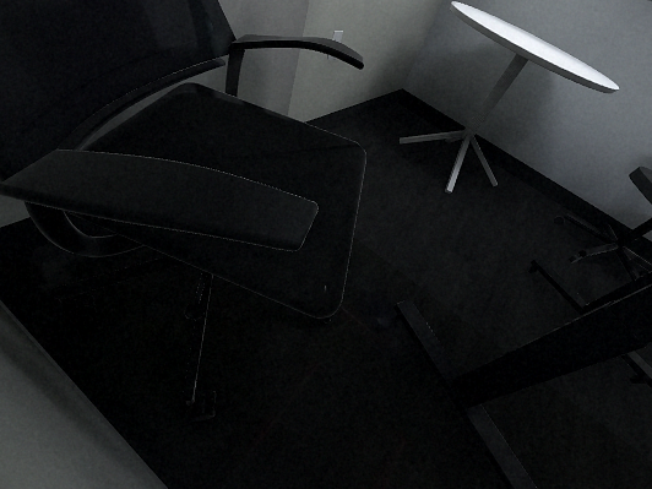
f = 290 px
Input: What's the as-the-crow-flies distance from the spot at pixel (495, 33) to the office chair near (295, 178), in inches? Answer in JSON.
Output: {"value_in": 46.8}
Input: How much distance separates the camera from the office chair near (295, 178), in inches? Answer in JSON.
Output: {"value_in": 24.2}
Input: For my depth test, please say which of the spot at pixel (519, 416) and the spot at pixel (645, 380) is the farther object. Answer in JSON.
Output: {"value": "spot at pixel (645, 380)"}
